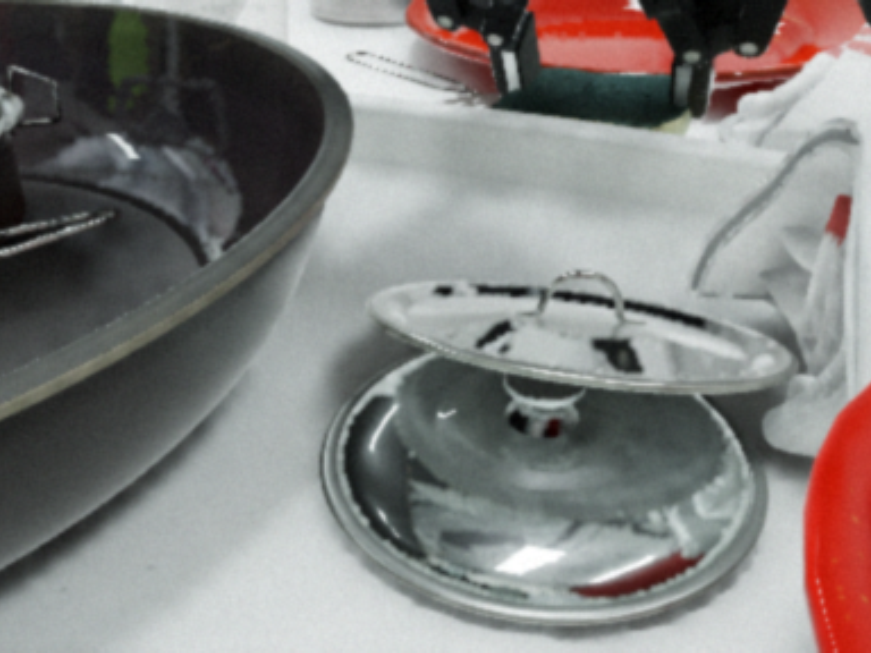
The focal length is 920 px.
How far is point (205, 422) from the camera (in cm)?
21.5
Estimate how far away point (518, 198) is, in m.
0.325
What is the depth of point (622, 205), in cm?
31.3
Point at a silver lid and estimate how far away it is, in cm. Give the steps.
Pixel: (661, 352)
Edge pixels: (367, 300), (793, 353)
Size in the image = √((793 - 367)² + (353 - 300)²) = 429 px
Physical size ≈ 9.8 cm
Depth = focal length × physical size / size in the image = 920 × 9.8 / 429 = 21.0 cm
